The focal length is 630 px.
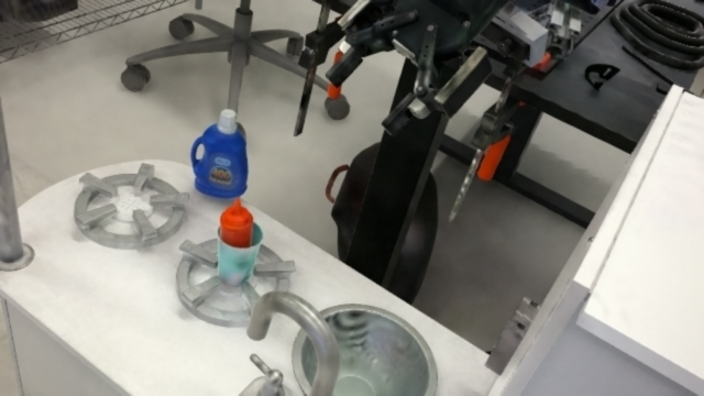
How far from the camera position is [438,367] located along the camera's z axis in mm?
714

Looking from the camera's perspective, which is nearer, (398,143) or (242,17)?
(398,143)

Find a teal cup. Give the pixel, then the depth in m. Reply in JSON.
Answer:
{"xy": [233, 263], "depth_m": 0.693}

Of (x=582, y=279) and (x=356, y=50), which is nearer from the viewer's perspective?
(x=582, y=279)

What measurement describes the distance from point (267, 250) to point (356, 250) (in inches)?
13.62

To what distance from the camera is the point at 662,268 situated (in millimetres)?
312

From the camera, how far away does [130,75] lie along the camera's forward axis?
175.6 cm

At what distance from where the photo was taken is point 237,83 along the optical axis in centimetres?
170.8

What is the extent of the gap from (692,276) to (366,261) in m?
0.810

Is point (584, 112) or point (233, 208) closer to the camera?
point (233, 208)

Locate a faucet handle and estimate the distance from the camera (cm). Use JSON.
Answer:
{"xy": [270, 384], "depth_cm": 58.0}

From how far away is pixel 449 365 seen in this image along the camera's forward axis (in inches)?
28.35

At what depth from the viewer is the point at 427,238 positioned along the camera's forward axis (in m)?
1.237

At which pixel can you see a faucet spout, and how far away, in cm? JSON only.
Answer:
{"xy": [321, 344], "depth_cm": 51.6}

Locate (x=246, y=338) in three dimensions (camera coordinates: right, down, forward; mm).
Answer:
(-115, 153, 688)

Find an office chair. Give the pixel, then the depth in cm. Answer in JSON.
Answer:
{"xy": [238, 44], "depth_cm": 180.5}

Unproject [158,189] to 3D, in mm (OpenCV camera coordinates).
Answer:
(-255, -11, 832)

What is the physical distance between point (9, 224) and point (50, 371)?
0.595ft

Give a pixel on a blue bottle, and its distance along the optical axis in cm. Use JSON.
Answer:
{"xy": [230, 179], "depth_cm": 82.2}

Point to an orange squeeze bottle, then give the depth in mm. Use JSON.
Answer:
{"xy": [234, 231], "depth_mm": 670}

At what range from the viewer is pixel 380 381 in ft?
2.465

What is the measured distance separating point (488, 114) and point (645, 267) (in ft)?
1.463

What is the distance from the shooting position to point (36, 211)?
76.3cm
